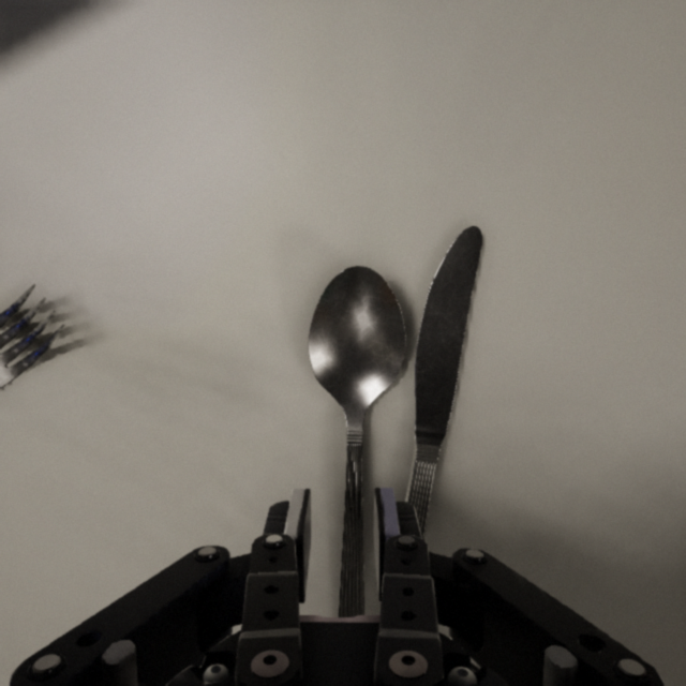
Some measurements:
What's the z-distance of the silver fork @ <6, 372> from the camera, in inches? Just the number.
9.7
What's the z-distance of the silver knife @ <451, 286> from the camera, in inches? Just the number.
9.3
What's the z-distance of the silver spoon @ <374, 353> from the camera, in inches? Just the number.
9.5
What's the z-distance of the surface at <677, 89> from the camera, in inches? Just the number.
8.9
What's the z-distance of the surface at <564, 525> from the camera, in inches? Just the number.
10.1
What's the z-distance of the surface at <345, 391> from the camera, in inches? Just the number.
9.6
